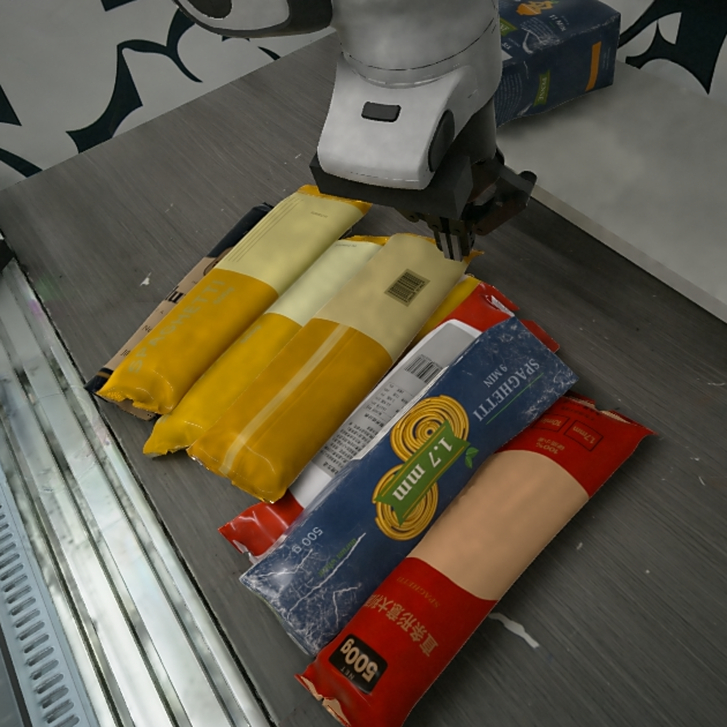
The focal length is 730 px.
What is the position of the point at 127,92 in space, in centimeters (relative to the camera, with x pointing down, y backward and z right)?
(-38.3, -102.2, -33.4)

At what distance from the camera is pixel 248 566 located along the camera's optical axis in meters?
0.51

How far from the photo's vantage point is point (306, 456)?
0.51 meters

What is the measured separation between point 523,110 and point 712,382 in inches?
12.27

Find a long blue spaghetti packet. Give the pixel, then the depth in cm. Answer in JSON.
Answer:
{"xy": [394, 491], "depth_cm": 47.2}

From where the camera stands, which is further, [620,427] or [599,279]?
[599,279]

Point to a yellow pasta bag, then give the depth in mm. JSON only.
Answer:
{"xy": [268, 274], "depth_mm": 653}

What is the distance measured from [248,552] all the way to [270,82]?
708 mm

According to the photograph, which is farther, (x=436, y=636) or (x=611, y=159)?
(x=611, y=159)

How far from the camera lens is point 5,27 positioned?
0.89m

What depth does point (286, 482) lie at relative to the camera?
494mm

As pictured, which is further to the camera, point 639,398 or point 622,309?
point 622,309

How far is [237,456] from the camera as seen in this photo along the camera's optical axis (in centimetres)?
50.3

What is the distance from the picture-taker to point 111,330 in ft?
2.32

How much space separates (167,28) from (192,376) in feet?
2.13

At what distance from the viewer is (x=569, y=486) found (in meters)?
0.48

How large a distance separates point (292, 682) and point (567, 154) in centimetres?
49.8

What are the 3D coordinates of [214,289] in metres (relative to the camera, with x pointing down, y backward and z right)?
(-0.066, -0.649, -0.134)

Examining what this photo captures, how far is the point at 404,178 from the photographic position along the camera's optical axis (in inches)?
15.27
